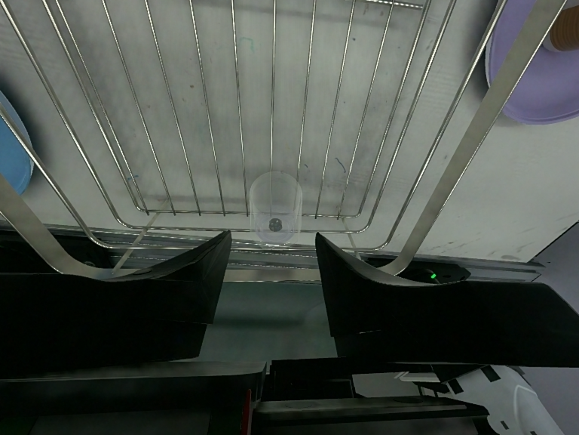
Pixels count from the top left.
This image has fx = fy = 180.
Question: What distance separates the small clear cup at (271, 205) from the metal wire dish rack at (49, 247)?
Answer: 0.175 meters

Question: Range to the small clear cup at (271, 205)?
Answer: 0.151 meters

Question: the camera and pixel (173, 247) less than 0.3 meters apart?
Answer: Yes

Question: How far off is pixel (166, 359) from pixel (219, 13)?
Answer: 0.239 meters

